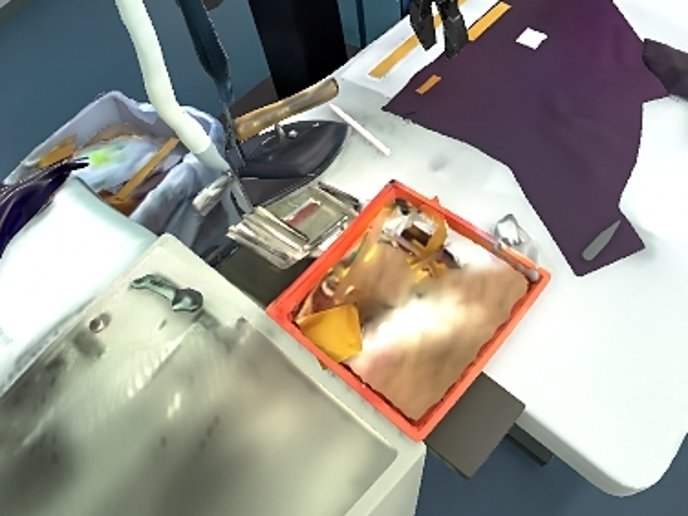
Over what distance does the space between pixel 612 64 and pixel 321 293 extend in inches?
27.52

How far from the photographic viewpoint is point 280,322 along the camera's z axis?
640mm

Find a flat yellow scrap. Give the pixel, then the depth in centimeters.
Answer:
[341, 328], 63.3 centimeters

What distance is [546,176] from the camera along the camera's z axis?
74.6 cm

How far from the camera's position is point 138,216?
0.927 meters

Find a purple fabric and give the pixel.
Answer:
(568, 110)

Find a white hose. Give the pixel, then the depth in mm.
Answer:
[132,8], 515 mm

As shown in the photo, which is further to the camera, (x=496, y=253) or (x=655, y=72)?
(x=655, y=72)

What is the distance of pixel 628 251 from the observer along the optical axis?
0.666 m

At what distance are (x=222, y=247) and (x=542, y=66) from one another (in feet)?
2.567

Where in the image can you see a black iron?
[291, 158]

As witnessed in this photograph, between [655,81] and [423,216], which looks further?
[655,81]

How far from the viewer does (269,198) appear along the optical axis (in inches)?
30.16

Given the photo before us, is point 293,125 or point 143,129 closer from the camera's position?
point 293,125

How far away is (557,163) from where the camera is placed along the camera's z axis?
757 mm

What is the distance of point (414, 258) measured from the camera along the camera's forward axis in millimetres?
675

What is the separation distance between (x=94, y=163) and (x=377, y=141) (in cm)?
71.8

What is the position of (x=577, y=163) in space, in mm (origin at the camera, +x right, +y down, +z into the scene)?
(352, -147, 748)

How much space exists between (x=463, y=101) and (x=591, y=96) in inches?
8.88

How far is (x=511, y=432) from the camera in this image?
1.237 m

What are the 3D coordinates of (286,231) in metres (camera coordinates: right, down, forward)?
(-0.080, -0.037, 0.742)
